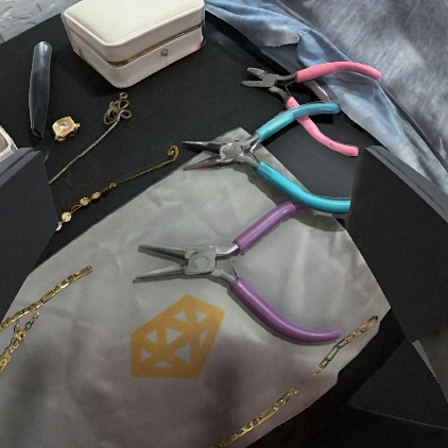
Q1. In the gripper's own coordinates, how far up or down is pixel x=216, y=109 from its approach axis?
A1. 0.018 m down

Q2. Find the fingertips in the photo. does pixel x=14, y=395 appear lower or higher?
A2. lower

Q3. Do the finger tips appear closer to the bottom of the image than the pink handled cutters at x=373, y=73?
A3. yes

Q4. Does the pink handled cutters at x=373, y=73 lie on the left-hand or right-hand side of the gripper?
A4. right

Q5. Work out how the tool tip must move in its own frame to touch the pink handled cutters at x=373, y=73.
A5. 0.128 m right, then 0.024 m up, then 0.149 m forward

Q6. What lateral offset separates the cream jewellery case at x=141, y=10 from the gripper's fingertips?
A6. 0.047 m left

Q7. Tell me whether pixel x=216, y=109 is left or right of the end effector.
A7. right

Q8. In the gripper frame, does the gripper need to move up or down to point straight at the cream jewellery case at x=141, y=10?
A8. up

